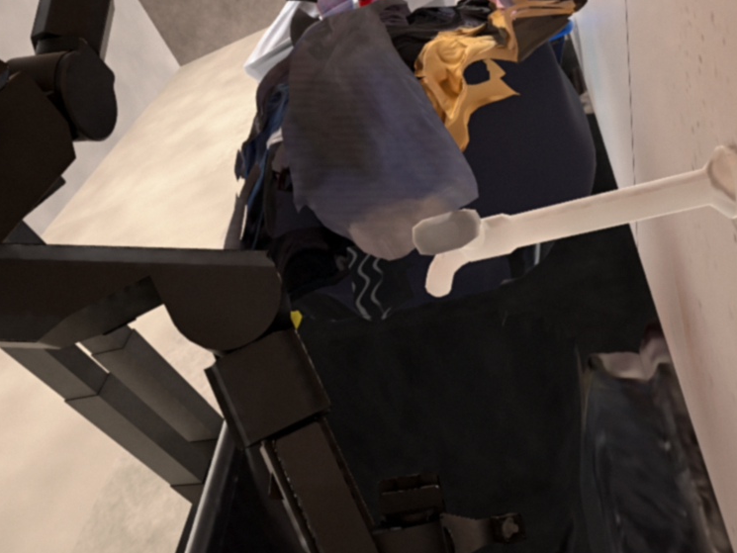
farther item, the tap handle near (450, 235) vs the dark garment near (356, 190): The dark garment
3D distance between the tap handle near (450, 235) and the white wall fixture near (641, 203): 9.2 centimeters
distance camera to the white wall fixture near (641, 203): 27.2 centimeters
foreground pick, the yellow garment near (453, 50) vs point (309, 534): Point (309, 534)
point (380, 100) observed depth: 59.2 centimeters
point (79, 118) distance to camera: 76.0 centimeters
